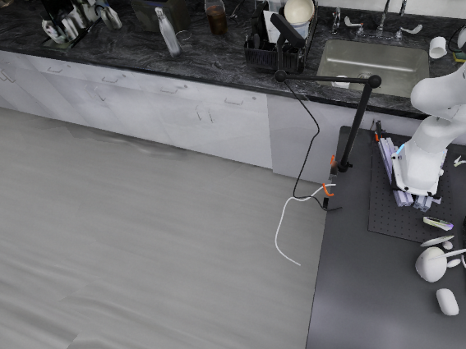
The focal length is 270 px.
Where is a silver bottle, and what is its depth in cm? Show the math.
Position in the image: (173, 41)
Edges: (159, 6), (176, 57)
Apparent size = √((176 - 159)² + (57 - 6)²) = 54 px
Physical size ≈ 26.0 cm
Distance = focal length · physical size / apparent size = 270 · 26.0 / 54 = 130.0 cm
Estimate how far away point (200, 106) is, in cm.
160.2
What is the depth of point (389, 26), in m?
1.493
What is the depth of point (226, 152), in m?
1.961
